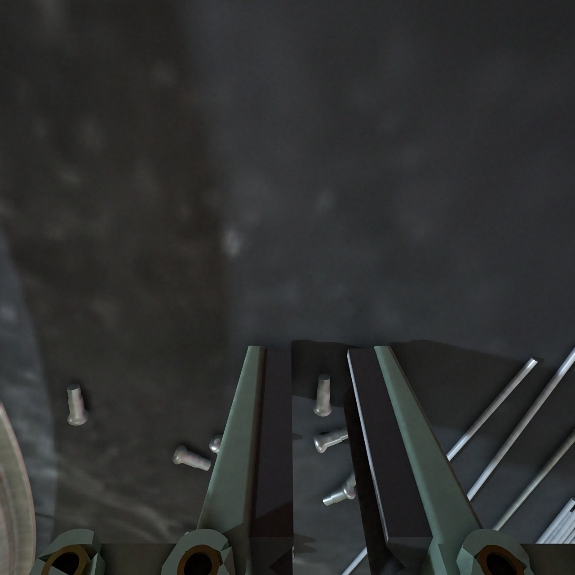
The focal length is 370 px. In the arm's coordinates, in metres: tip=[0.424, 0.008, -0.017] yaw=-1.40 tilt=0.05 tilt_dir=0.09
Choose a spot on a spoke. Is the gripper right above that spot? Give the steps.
Spoke: at (518, 378)
Spot straight below the gripper: (316, 360)
Error right in the picture ≈ 0.064 m
Error up in the picture ≈ -0.005 m
Picture right, in the arm's axes = (cos(yaw), sin(yaw)) = (cos(-1.40), sin(-1.40)) = (0.170, -0.985)
Picture up, in the arm's axes = (-sin(yaw), cos(yaw)) = (0.985, 0.170)
Move = error right * picture right + error up * picture up = 0.064 * (0.170, -0.985) + (-0.005) * (0.985, 0.170) = (0.006, -0.064) m
Target = tip + move = (0.424, 0.008) + (0.006, -0.064) = (0.430, -0.056) m
Length of the move = sqrt(0.006^2 + (-0.064)^2) = 0.064 m
Lined up (within 0.02 m)? 0.064 >= 0.02, so no
